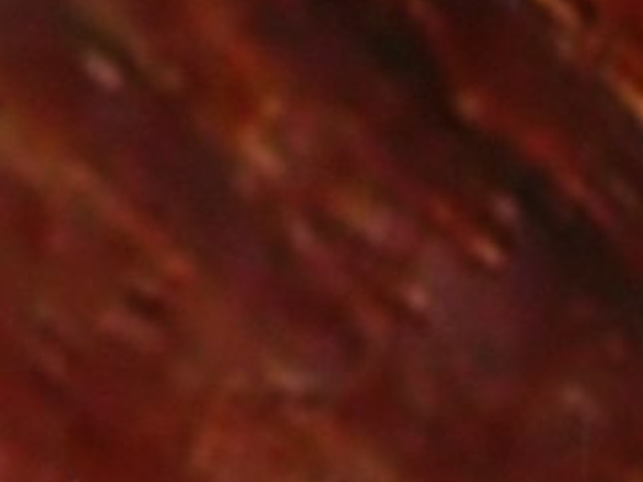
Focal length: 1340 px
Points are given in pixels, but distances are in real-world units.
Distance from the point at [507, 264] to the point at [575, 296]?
1.3 centimeters.
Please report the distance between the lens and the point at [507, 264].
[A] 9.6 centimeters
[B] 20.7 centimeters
B
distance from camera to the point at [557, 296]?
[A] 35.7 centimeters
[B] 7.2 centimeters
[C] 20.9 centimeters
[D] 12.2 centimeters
C
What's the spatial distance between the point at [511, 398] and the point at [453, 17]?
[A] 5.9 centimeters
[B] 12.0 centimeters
A
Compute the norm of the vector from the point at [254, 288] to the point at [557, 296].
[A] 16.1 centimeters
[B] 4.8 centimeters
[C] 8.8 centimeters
B
